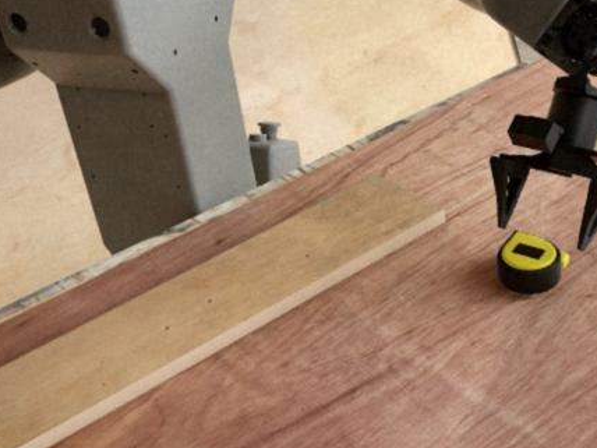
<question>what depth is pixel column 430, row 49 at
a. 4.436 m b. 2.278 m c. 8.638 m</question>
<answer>b</answer>
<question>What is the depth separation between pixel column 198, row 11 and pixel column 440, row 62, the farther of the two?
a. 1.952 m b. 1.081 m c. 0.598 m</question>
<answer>b</answer>
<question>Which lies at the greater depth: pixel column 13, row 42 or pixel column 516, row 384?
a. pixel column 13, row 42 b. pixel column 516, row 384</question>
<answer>a</answer>
